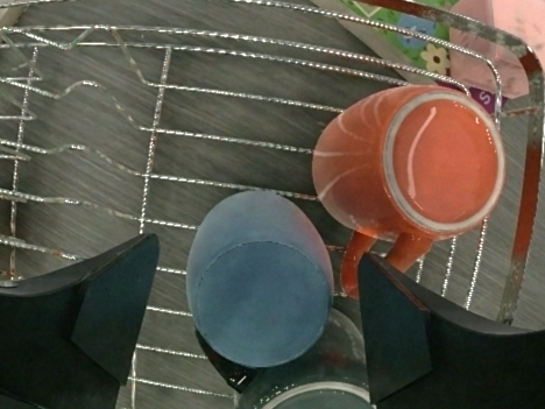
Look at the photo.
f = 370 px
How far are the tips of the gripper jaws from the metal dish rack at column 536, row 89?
~16.4 centimeters.

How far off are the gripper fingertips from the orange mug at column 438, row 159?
~7.8 centimeters.

